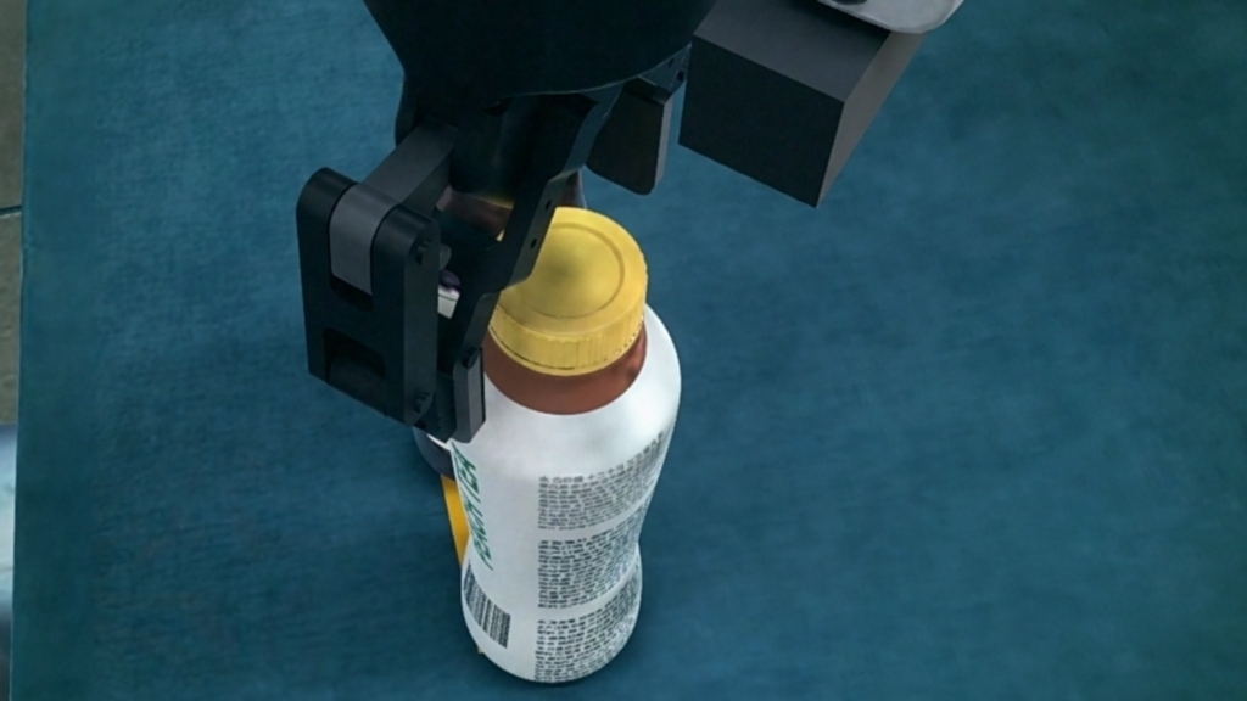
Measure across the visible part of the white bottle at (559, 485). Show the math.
Real span ~ 5.9 cm
Edge pixels: (453, 465), (649, 503)
Span in pixels = sqrt((649 - 453)**2 + (503 - 465)**2) = 200 px
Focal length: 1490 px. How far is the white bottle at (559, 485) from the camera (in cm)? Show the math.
Distance from the camera = focal length * real span / span in pixels = 1490 * 5.9 / 200 = 44.0 cm
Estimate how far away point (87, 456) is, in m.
0.581
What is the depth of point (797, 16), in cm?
22.5
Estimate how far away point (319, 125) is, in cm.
67.6
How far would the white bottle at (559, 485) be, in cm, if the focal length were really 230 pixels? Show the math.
Distance from the camera = focal length * real span / span in pixels = 230 * 5.9 / 200 = 6.8 cm
